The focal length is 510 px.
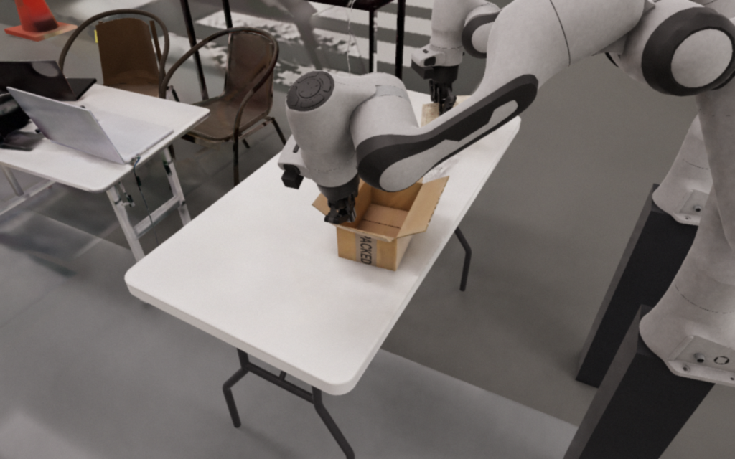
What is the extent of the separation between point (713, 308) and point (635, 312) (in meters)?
0.705

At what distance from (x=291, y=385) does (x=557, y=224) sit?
1669mm

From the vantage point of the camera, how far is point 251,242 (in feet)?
4.066

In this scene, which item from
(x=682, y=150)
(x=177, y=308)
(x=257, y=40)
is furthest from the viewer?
(x=257, y=40)

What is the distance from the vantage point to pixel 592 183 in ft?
9.103

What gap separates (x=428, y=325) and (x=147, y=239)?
1.384 metres

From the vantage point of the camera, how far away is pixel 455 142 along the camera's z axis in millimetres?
674

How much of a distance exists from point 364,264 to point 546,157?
84.37 inches

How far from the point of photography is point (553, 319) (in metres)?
2.043

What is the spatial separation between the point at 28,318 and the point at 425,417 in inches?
63.61

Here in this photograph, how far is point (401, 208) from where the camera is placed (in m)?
1.326

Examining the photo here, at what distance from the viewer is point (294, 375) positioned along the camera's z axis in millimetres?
988

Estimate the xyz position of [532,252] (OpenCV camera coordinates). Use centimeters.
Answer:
(76.2, 10.4, 235.0)

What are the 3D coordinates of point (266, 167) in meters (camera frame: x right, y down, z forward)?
(-0.295, -0.182, 1.494)

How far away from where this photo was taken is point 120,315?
2.064m

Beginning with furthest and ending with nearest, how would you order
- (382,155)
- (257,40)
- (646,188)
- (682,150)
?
1. (646,188)
2. (257,40)
3. (682,150)
4. (382,155)

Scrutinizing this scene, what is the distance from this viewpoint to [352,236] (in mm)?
1135

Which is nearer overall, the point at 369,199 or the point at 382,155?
the point at 382,155

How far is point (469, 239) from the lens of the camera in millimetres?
2420

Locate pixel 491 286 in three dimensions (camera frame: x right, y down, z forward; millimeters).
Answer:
(529, 244, 2183)

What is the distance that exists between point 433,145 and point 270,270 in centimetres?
62.0

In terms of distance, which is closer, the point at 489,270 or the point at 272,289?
the point at 272,289

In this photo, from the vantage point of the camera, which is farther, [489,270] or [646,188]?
[646,188]
